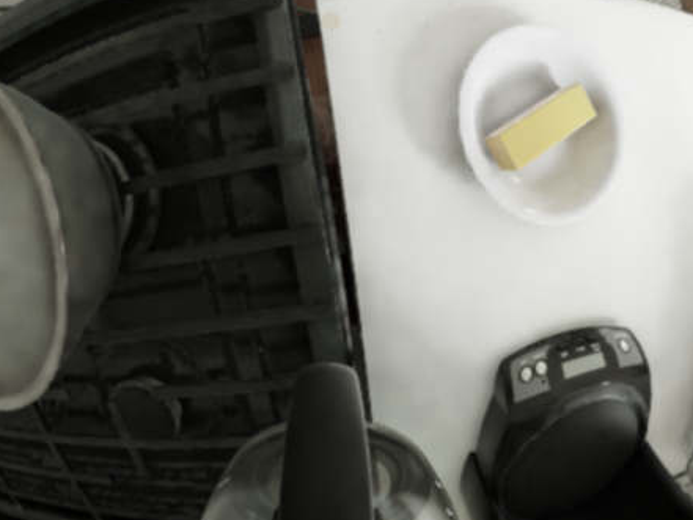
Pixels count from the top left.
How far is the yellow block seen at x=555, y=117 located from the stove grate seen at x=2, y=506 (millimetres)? 749 mm
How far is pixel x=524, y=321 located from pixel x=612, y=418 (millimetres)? 131 mm
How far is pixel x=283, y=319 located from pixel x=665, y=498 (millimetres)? 376 mm
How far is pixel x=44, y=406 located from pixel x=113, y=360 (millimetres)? 132 mm
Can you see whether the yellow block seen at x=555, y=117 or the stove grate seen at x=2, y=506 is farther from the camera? The stove grate
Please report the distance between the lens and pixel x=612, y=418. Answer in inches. 10.7 in
